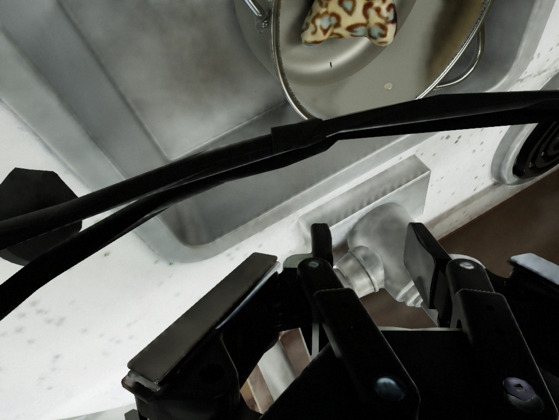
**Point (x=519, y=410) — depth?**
That's 66 mm.

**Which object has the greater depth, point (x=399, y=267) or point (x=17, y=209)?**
That would be point (x=399, y=267).

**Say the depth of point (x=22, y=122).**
Depth: 119 mm.

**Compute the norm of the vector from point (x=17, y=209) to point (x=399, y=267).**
Looks like 186 mm.

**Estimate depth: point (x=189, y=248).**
About 197 mm.

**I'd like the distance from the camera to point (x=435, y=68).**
I'd say 209 mm.

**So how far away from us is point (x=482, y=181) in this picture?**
Approximately 323 mm.

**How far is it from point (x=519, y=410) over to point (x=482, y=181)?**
About 298 mm apart.

